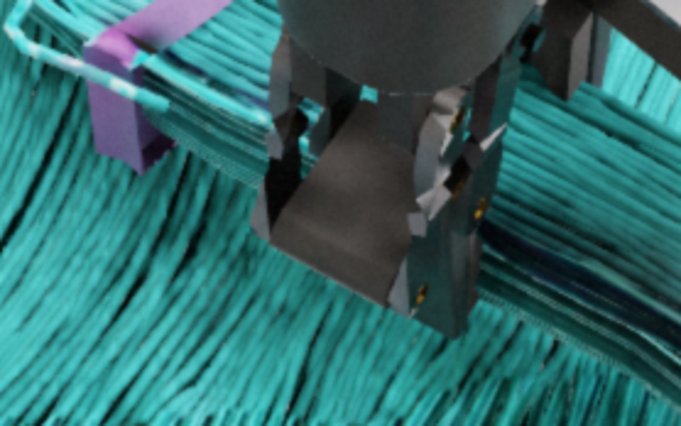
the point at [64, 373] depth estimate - 69.0 cm
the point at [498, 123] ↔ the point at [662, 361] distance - 7.7 cm
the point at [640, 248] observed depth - 63.4 cm
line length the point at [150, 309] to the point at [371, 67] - 16.7 cm
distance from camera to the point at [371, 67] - 54.1 cm
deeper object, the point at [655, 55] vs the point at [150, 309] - the point at [150, 309]
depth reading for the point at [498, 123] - 58.6 cm
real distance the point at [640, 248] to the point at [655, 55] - 7.9 cm
